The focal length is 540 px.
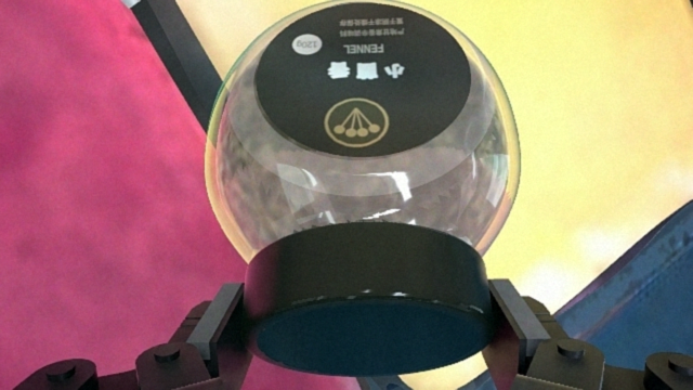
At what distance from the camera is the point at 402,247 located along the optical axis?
120 mm

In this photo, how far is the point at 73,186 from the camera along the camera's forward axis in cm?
21.8

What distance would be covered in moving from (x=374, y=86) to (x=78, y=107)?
0.137 metres

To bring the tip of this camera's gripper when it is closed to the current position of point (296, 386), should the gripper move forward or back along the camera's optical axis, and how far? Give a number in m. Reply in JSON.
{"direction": "forward", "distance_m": 0.098}

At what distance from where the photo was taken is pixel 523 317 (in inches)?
4.84

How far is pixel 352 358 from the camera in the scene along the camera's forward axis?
0.151 meters

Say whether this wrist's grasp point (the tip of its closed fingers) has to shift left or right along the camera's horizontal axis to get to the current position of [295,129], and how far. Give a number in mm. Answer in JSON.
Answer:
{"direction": "left", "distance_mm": 18}

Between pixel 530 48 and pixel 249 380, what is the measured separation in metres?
0.219

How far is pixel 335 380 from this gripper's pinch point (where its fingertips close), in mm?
118

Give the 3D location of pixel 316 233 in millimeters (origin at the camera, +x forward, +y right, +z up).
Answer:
(123, -7, -9)

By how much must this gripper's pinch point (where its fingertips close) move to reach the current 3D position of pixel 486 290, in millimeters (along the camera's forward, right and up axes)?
(-20, 29, 10)

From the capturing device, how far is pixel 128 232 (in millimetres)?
225

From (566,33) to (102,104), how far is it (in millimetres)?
239

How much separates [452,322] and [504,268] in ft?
0.563

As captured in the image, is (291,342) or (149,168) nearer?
(291,342)

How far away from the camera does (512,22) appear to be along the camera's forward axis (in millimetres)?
287

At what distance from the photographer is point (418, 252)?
0.394ft

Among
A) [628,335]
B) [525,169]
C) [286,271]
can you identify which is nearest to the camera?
[286,271]

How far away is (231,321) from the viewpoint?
0.422ft

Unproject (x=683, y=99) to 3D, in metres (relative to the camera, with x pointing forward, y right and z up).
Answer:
(0.330, 0.204, 0.058)

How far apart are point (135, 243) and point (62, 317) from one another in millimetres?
40

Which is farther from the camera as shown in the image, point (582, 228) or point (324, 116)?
point (582, 228)

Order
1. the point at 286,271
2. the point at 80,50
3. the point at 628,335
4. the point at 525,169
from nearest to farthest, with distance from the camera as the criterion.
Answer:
1. the point at 286,271
2. the point at 80,50
3. the point at 525,169
4. the point at 628,335

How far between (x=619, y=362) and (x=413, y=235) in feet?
0.865

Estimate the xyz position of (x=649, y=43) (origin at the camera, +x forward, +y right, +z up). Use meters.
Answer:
(0.320, 0.178, 0.089)

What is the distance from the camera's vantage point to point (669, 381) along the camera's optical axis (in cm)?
9.5
